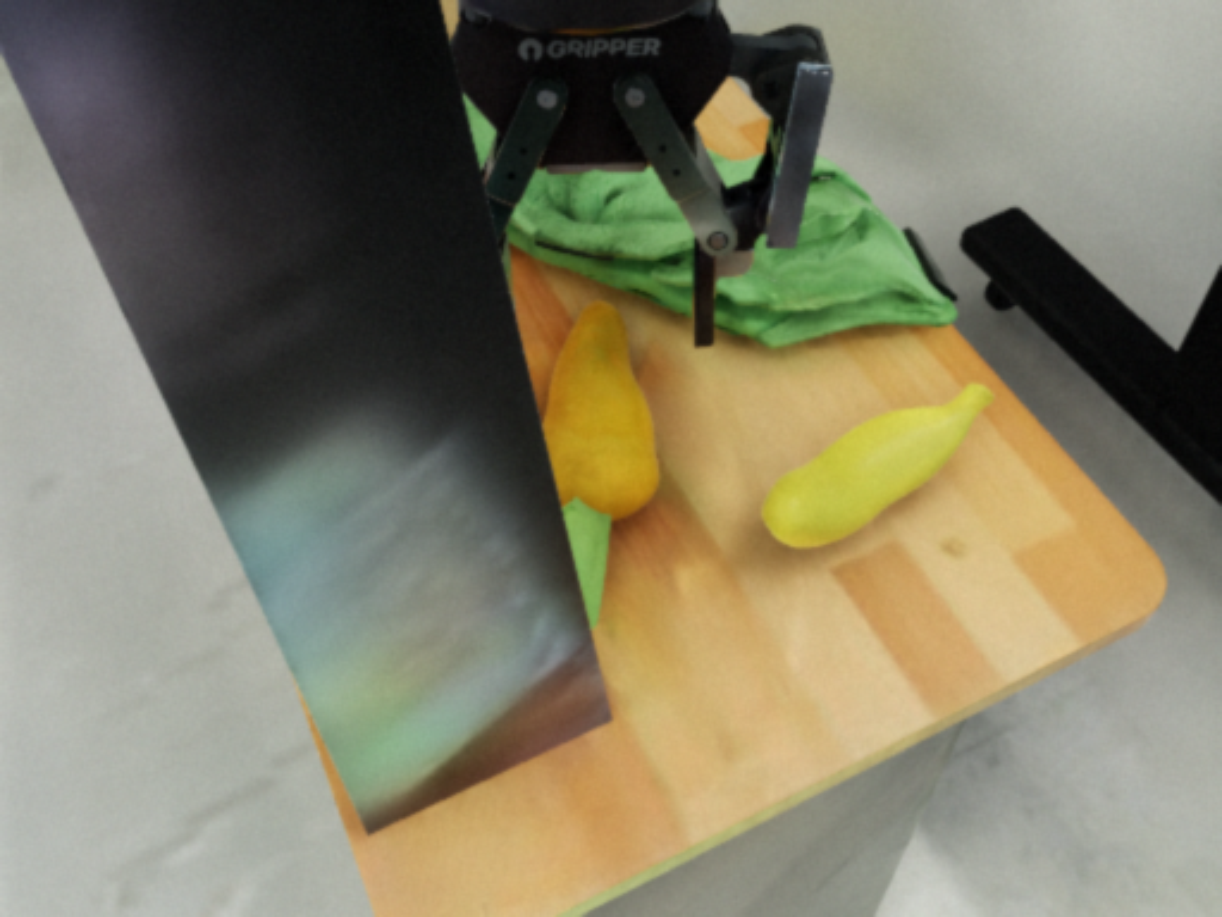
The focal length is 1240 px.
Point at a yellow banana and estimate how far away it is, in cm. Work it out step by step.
Pixel: (798, 500)
Endpoints: (856, 426), (903, 496)
Size in the image = √((903 - 856)² + (496 - 426)²) = 84 px
Physical size ≈ 3.0 cm
Depth = focal length · physical size / size in the image = 1240 · 3.0 / 84 = 44.3 cm
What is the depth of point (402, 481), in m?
0.266
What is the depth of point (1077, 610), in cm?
42.9
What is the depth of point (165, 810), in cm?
99.3
